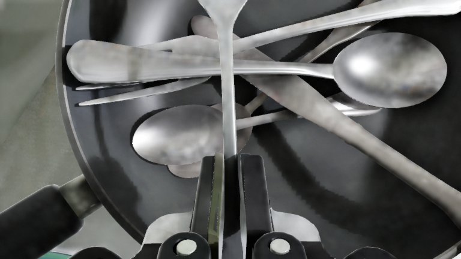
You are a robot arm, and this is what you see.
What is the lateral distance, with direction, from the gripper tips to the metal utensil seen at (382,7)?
Right by 0.067m.
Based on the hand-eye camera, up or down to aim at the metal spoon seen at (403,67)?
Up.
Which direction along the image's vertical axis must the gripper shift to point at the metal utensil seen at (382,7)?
Up.
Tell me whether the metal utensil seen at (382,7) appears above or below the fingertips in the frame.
Above.
